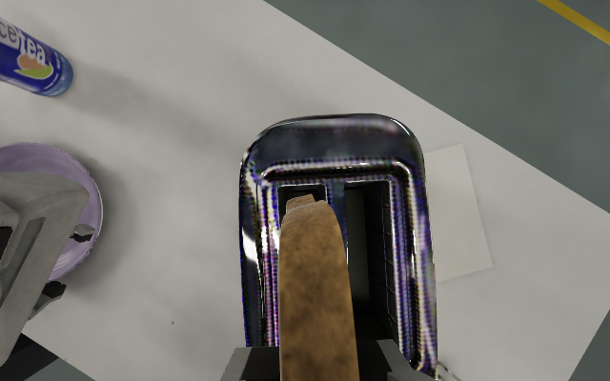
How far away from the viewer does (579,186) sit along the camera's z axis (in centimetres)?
107.7

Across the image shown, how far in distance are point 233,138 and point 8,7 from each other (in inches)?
15.68

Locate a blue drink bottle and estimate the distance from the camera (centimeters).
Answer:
[25, 50], 33.4 centimeters

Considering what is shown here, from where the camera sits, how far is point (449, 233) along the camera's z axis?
1.319ft

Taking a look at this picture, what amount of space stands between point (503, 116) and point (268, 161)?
1.227 meters

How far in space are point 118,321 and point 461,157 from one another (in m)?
0.562

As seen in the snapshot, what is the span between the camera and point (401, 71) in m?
1.089

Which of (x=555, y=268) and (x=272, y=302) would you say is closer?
(x=272, y=302)

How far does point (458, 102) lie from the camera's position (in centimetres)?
108.6

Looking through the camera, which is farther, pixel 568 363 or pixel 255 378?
pixel 568 363

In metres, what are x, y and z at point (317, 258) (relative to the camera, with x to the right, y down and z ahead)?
(0.003, 0.016, 0.065)

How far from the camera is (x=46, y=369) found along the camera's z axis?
103.9 centimetres

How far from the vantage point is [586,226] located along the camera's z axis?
0.406 metres

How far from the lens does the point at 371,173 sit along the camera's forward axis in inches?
8.60

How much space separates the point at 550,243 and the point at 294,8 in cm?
114.5

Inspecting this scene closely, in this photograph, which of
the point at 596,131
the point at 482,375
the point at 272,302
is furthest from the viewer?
the point at 596,131

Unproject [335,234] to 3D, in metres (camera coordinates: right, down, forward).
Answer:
(0.008, 0.012, 0.070)

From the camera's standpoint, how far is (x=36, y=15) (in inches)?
16.18
